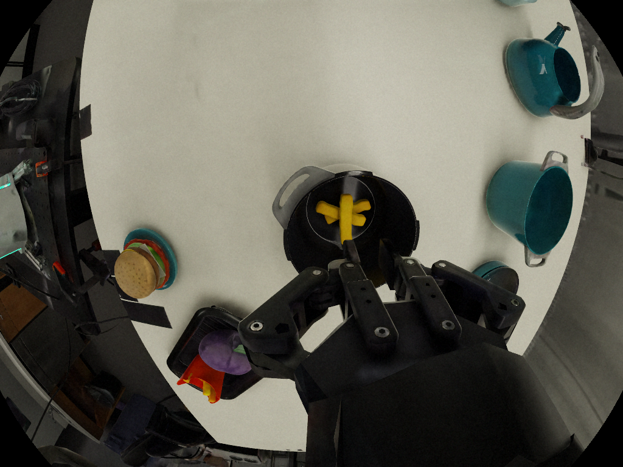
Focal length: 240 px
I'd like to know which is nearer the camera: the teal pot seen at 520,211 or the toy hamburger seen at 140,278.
I'd say the teal pot.

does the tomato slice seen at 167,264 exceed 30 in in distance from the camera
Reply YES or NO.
NO

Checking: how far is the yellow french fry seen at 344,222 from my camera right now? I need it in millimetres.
I'd say 242 mm.

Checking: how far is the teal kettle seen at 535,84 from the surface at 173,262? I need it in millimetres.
Estimated: 535 mm.

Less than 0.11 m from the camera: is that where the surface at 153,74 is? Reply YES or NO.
NO

